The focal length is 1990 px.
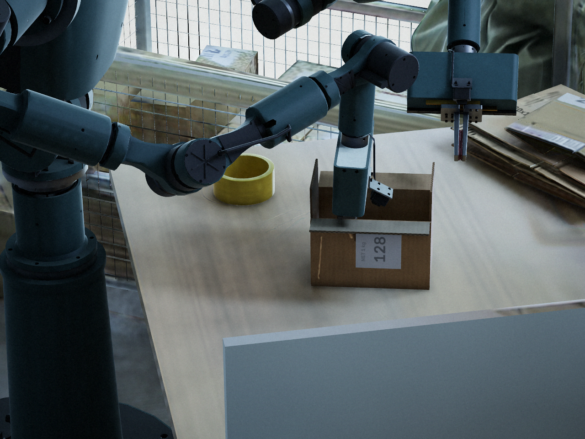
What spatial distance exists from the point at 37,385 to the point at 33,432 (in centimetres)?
8.9

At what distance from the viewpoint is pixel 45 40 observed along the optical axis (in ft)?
8.40

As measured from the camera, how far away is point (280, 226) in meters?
2.89

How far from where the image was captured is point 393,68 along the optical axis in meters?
2.54

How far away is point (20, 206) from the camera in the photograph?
2878 millimetres

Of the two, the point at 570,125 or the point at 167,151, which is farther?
the point at 570,125

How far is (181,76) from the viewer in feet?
12.03

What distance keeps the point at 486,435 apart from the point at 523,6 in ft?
5.11

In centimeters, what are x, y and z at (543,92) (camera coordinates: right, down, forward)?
(39.9, -20.2, 316.6)

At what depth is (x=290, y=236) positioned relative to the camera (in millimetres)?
2860

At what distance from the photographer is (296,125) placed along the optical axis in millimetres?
2507

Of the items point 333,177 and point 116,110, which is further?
point 116,110

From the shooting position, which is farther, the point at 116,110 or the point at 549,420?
the point at 116,110

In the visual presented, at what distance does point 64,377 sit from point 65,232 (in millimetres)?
231

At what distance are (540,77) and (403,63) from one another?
0.86m

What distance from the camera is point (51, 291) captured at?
2.90 meters

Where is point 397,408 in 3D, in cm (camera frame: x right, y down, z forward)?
(10.1, 18.3, 192.5)
